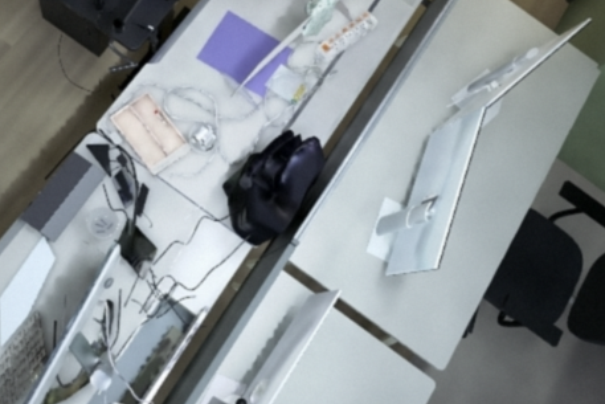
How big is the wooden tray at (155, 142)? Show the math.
Real span ~ 28.8 cm
Endpoints: (128, 104), (173, 163)
Span in the image = sqrt((173 - 128)**2 + (163 - 104)**2) = 74 px
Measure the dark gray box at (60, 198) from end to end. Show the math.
Real span ~ 30.5 cm
Endpoints: (37, 230), (89, 161)
Span in the image = sqrt((89 - 37)**2 + (230 - 161)**2) = 86 px
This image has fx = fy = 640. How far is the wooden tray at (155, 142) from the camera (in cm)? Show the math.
Depth = focal length * real span / span in the image = 640 * 28.8 / 74 = 249.1 cm
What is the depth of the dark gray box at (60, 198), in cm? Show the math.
Depth = focal length * real span / span in the image = 640 * 30.5 / 86 = 227.0 cm
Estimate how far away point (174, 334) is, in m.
2.31
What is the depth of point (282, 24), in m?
2.68
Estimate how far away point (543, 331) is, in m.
2.56
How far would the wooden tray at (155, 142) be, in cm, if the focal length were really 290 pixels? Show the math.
Depth = focal length * real span / span in the image = 290 * 28.8 / 74 = 112.9 cm
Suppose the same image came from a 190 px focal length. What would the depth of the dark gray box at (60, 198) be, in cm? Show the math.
Depth = focal length * real span / span in the image = 190 * 30.5 / 86 = 67.4 cm
